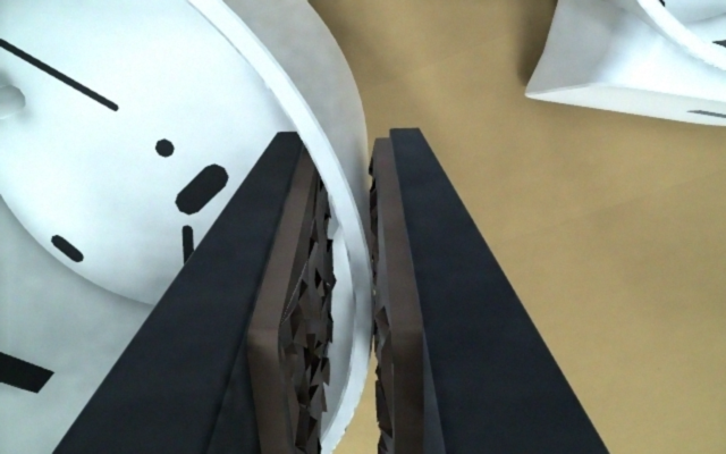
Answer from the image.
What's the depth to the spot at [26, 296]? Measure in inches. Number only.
4.5
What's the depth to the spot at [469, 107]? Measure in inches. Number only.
6.0
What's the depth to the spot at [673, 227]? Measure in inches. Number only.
6.5
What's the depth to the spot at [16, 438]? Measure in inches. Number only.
3.7
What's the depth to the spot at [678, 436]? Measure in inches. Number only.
7.8
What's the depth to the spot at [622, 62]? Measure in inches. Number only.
3.8
